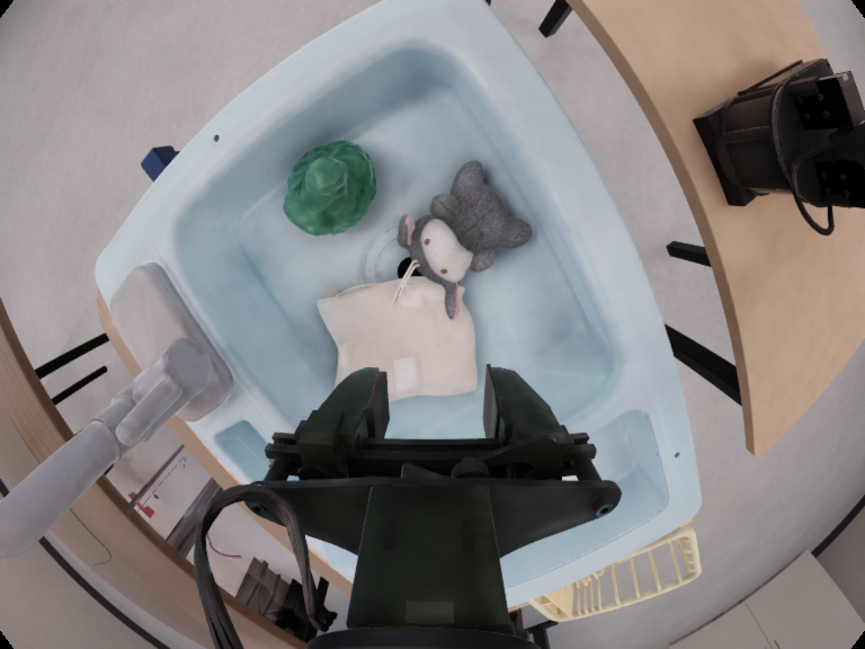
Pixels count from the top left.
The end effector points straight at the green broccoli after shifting 2 inches to the left and 3 inches up.
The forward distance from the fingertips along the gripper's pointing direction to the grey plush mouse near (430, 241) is 2 inches.
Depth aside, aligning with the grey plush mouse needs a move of 0 inches to the left and 2 inches up.
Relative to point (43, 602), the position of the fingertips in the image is higher.
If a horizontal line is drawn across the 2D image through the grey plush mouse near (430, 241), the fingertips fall below it.
